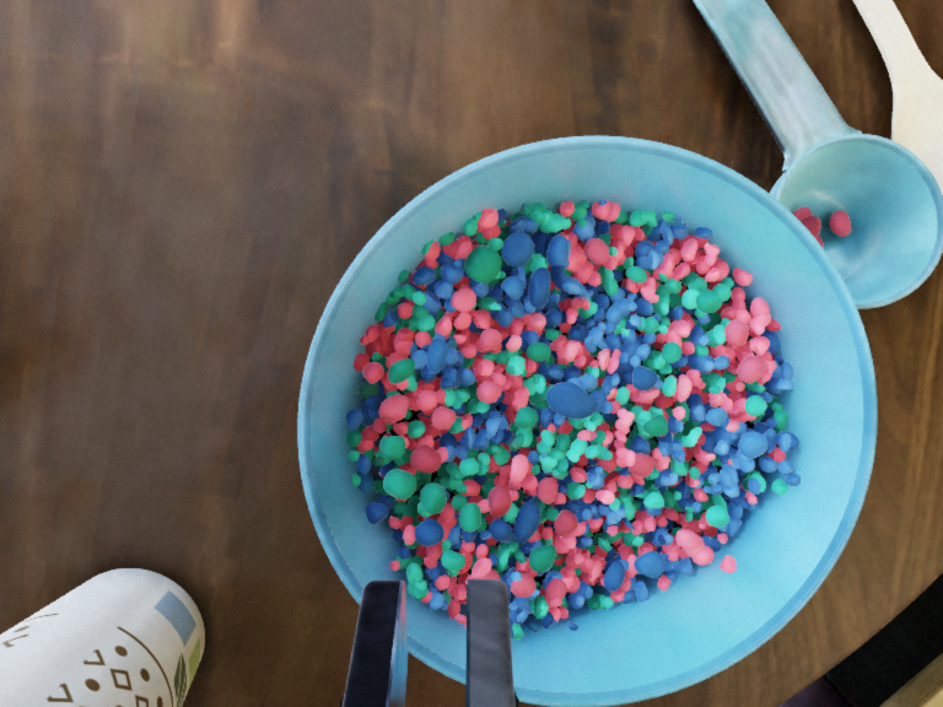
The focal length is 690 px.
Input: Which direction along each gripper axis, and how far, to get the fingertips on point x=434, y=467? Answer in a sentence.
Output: Move 1 cm to the left, 4 cm down and 9 cm forward.
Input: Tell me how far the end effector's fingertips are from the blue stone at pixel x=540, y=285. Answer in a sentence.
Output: The blue stone at pixel x=540, y=285 lies roughly 12 cm from the fingertips.
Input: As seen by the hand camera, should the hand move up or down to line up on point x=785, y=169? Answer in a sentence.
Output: For the fingers to point right at point x=785, y=169, the wrist-cam view says move up.
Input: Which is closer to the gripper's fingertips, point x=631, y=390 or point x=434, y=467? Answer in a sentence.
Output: Between point x=434, y=467 and point x=631, y=390, the end-of-arm tool is nearest to point x=434, y=467.
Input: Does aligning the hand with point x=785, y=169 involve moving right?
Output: yep
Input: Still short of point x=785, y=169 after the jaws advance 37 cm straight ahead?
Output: nope
